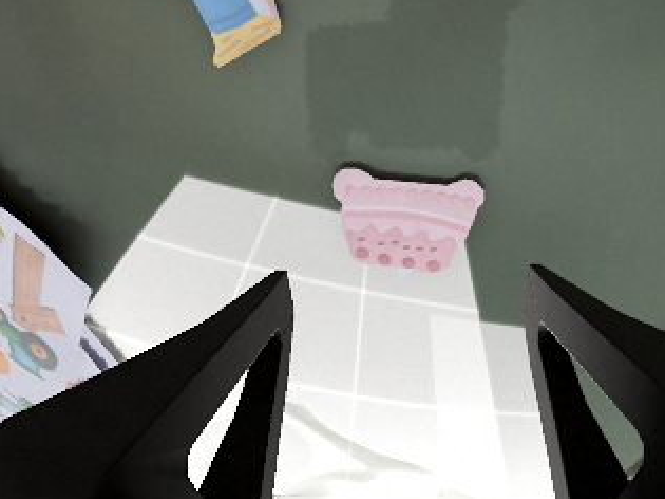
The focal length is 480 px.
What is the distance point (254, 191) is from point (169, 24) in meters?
0.058

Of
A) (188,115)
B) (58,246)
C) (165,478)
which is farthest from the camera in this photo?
(58,246)

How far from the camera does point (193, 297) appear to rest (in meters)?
0.186

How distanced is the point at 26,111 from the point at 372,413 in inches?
7.45

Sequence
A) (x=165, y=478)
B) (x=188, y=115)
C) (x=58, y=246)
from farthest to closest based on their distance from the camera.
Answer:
(x=58, y=246) → (x=188, y=115) → (x=165, y=478)

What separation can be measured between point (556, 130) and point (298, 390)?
151 mm

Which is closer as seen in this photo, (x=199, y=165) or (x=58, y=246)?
(x=199, y=165)

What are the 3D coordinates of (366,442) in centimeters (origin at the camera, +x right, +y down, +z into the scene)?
(1.4, 9.8, 23.3)

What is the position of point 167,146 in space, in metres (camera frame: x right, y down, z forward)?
(-0.054, -0.031, 0.149)

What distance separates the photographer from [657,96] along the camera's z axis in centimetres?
11.8

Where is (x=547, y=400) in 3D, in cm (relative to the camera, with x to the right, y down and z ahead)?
(4.4, 3.4, 9.3)

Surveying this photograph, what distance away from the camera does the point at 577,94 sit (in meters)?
0.122

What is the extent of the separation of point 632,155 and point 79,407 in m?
0.155

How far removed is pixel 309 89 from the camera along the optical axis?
132 mm

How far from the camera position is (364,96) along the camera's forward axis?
13.1 centimetres

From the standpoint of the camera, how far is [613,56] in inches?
4.45

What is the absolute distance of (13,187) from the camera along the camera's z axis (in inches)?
6.66

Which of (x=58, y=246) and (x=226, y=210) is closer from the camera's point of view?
(x=226, y=210)

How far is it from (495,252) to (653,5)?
0.310ft

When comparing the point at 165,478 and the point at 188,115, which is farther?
the point at 188,115

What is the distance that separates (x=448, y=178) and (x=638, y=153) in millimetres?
63

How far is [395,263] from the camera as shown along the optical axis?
0.159 m

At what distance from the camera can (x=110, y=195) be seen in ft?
0.536
